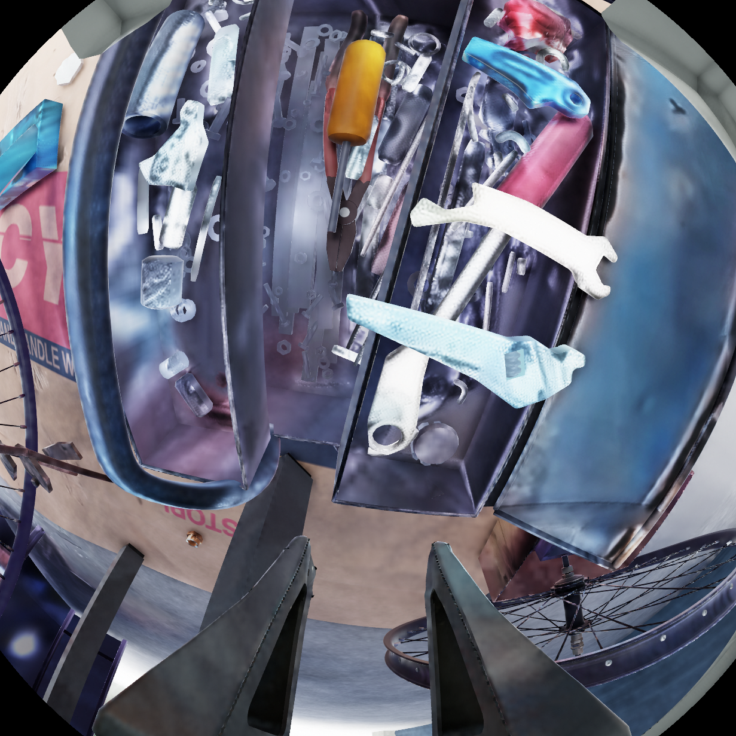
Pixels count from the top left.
Next: the flat white spanner at (528,223) or the light blue wrench at (523,372), which is closer to the camera?
(A) the flat white spanner
(B) the light blue wrench
Answer:
(A) the flat white spanner
depth from camera for the bicycle wheel at (568,585)
(A) 0.595 meters
(B) 0.133 meters
(C) 1.255 meters
(D) 0.282 meters
Answer:
(D) 0.282 meters
depth of pixel (515,541)
(A) 0.183 meters
(B) 0.103 meters
(C) 0.325 meters
(D) 0.577 meters
Answer:
(C) 0.325 meters
What depth does the camera see pixel (538,413) at?
(A) 0.093 meters
(B) 0.174 meters
(C) 0.326 meters
(D) 0.612 meters
Answer:
(B) 0.174 meters
